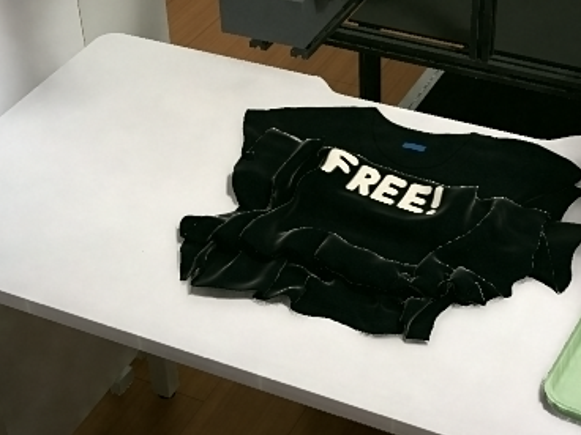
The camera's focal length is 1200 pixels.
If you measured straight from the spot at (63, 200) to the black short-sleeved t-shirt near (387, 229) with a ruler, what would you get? It comes to 0.44 m.
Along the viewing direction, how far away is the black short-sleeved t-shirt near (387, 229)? Looks like 1.52 m.
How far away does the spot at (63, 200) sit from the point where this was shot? The spot at (63, 200) sits about 1.62 m away.
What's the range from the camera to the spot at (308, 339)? About 1.38 m from the camera.
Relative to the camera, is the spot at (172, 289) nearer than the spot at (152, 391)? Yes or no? yes
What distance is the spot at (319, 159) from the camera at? About 1.60 m from the camera.
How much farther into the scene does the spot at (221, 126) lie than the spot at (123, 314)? 0.31 m more distance.
